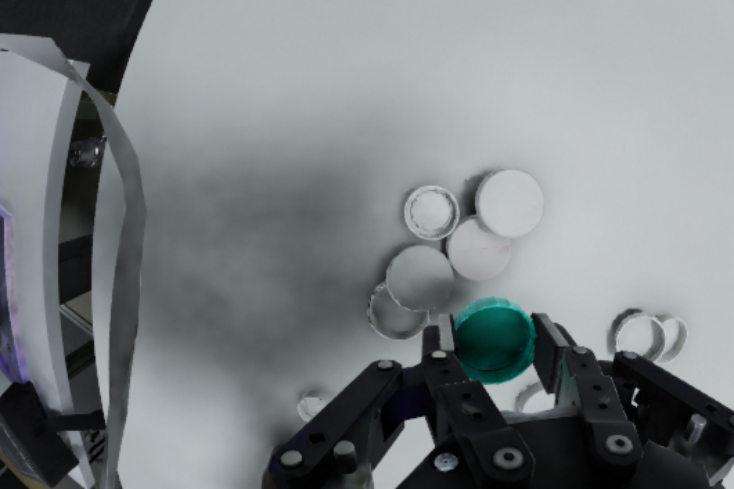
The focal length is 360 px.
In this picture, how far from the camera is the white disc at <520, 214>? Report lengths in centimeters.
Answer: approximately 19.1 centimeters
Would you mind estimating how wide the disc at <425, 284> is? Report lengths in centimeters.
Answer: approximately 4.0 centimeters
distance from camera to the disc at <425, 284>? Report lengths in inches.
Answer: approximately 8.2 inches
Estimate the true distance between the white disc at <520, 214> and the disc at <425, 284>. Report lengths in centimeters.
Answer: approximately 6.8 centimeters
